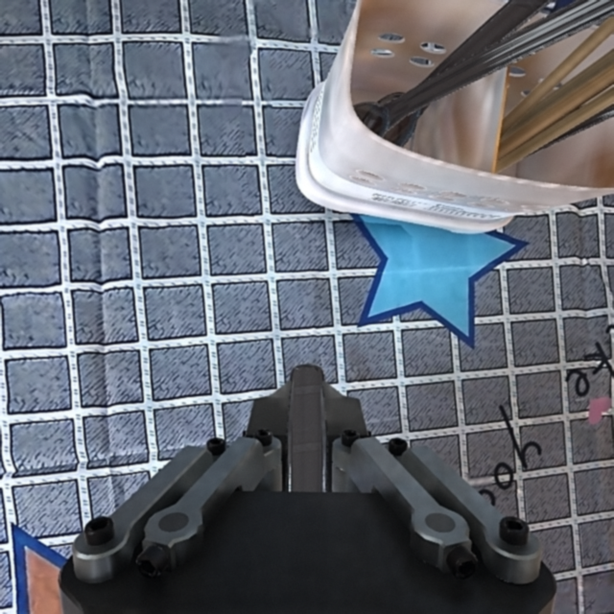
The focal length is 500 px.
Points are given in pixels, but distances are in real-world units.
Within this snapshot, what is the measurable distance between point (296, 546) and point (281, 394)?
0.265 ft

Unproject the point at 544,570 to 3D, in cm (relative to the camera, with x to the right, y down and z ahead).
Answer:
(4.5, 5.0, 9.6)

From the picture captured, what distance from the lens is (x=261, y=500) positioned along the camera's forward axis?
0.378 feet

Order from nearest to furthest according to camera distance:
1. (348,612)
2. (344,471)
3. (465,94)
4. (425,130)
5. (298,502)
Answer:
(348,612), (298,502), (344,471), (465,94), (425,130)

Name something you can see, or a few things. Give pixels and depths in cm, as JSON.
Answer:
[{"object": "black spoon", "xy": [499, 56], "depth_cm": 24.3}, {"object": "plain wooden chopstick", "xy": [538, 120], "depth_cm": 27.4}]

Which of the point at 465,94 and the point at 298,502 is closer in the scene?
the point at 298,502

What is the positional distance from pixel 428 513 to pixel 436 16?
0.812ft

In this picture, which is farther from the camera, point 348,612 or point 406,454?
point 406,454

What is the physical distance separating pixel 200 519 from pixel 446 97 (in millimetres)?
294

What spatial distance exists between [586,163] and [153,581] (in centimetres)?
31.3

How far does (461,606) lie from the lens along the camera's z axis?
8.7 centimetres

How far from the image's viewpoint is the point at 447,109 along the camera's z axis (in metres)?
0.308

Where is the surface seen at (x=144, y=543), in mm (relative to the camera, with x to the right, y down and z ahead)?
(-30, 44, 94)

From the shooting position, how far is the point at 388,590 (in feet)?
0.297

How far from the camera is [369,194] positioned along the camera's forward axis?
1.048ft

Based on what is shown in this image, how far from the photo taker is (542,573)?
3.75 inches

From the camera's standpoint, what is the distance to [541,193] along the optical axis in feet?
0.848

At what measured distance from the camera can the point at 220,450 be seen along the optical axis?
0.135 meters
